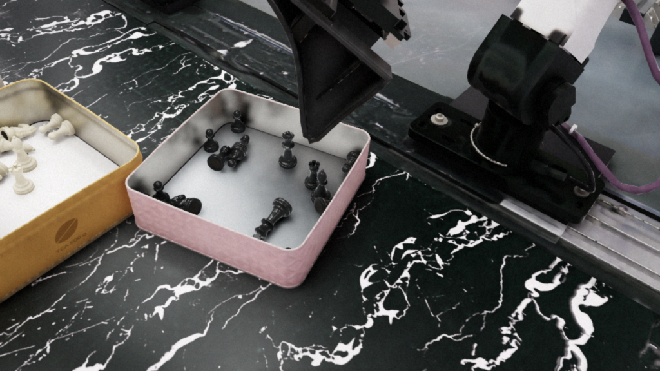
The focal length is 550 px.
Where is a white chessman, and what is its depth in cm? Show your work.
Location: (29, 165)
Edges: (10, 143), (32, 170)
Size in the image = √((32 − 10)² + (170 − 143)²) = 35 px
Physical size ≈ 3.3 cm
Depth = focal length × physical size ÷ size in the image = 550 × 3.3 ÷ 35 = 51.9 cm
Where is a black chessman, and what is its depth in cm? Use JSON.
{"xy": [286, 163], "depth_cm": 56.1}
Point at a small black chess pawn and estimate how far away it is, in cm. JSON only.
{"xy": [211, 145], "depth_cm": 57.1}
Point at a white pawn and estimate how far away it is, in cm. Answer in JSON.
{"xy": [69, 127], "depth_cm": 57.2}
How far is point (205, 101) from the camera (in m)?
0.648
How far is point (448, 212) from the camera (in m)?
0.541
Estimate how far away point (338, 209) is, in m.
0.503
